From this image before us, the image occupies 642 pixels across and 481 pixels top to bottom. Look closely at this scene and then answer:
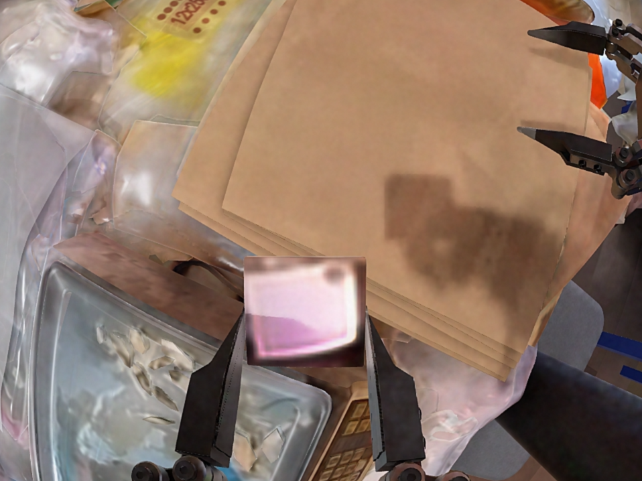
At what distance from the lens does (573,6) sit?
0.212 metres

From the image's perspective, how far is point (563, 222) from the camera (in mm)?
223

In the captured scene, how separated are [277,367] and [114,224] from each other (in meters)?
0.208

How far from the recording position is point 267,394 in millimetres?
180

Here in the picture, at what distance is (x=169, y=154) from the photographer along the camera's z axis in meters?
0.251

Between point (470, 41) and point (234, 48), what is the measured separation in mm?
233

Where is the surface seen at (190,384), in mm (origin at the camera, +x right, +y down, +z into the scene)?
(-40, 44, 84)

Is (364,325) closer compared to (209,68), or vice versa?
(364,325)

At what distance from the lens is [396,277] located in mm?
225

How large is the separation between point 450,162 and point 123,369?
291 millimetres

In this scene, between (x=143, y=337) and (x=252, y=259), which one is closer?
(x=252, y=259)

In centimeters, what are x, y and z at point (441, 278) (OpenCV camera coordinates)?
(9.1, 2.9, 22.6)

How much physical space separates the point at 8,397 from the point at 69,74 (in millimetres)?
359

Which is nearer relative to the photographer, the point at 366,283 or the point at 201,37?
the point at 366,283

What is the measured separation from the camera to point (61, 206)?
22.2cm

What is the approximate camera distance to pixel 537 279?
22.4cm

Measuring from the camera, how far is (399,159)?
8.98 inches
